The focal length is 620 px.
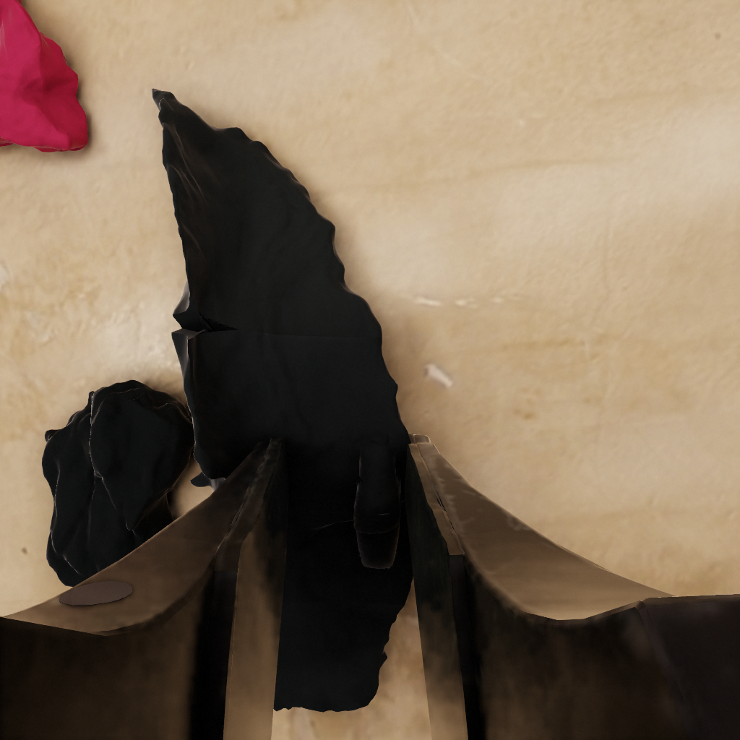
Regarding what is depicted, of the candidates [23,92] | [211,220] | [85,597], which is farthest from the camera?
[23,92]

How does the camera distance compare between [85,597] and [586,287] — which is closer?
[85,597]

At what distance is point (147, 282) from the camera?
0.18 m

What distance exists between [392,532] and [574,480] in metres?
0.05

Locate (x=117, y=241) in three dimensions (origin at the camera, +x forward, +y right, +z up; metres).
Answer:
(0.176, -0.071, 0.036)

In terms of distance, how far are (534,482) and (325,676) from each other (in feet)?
0.25

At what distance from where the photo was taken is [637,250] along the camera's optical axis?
0.489ft

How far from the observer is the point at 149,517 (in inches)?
6.77

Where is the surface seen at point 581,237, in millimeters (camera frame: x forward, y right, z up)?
(151, 51, 32)

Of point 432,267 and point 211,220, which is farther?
point 432,267

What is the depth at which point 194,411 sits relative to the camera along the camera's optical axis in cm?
12.4

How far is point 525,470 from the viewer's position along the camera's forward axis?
6.36 inches

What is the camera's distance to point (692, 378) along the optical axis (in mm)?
150

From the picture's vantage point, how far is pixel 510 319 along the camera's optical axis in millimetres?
157

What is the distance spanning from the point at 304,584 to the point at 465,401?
0.06 meters

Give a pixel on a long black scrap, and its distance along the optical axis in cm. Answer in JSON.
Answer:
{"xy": [316, 379], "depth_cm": 13.8}

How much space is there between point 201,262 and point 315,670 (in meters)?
0.11

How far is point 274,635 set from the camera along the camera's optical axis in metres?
0.12
